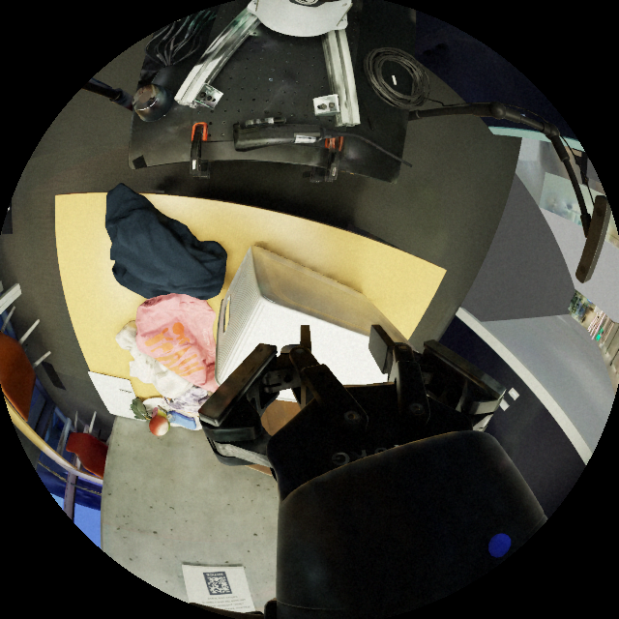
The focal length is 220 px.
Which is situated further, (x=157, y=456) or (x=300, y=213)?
(x=300, y=213)

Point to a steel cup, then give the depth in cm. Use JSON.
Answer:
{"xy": [157, 115], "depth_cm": 21.8}

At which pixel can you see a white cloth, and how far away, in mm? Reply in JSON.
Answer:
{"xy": [170, 387], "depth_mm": 523}

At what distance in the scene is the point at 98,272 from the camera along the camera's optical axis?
373 millimetres

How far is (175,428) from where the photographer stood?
2.438 ft

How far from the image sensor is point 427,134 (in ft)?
3.30

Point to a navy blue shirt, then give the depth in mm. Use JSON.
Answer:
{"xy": [144, 237], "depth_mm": 326}

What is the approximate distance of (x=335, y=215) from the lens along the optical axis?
1.22 meters

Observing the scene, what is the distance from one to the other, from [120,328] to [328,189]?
1.18 metres

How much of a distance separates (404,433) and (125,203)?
553 millimetres

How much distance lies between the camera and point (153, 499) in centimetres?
43.8

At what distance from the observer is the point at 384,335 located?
14.6cm

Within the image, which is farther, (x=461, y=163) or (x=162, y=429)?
(x=461, y=163)

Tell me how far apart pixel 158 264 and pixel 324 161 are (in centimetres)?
39.7

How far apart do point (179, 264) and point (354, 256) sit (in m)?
0.43

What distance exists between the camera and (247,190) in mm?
1007

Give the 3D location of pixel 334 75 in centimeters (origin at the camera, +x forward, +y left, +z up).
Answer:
(23.8, -4.6, 43.5)

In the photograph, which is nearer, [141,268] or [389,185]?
[141,268]

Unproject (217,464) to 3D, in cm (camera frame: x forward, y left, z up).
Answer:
(68.5, 37.9, -63.6)

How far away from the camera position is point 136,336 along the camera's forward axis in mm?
438
